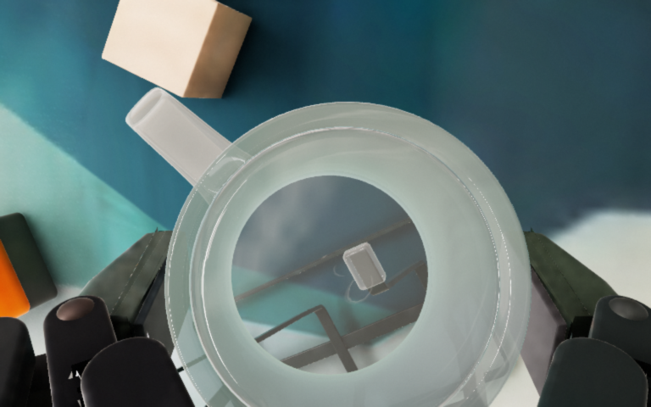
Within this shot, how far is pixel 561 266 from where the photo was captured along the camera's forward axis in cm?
11.5

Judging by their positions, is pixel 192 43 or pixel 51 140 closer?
pixel 192 43

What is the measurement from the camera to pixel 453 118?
1.217 ft

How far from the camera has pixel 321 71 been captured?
0.38 metres

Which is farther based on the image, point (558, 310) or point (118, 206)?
point (118, 206)

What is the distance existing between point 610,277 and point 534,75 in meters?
0.14

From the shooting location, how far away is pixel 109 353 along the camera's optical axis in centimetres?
6.8

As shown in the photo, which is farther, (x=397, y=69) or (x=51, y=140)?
(x=51, y=140)

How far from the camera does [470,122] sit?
36.9 centimetres

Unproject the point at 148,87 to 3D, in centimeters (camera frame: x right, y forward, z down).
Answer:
(-12.9, 41.2, -8.4)

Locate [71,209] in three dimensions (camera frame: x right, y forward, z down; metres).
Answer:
(-0.199, 0.442, 0.004)

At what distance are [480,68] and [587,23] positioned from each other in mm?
68

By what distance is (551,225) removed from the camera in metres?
0.37

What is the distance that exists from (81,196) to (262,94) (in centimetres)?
16.7

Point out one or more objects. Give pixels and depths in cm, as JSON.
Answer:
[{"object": "clear container", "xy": [335, 244], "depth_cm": 11.1}, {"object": "light wooden block", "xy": [171, 40], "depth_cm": 33.8}]

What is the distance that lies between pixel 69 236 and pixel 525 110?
352mm

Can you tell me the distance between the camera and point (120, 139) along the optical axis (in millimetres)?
424

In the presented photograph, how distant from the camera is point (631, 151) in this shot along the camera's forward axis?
35.2 cm
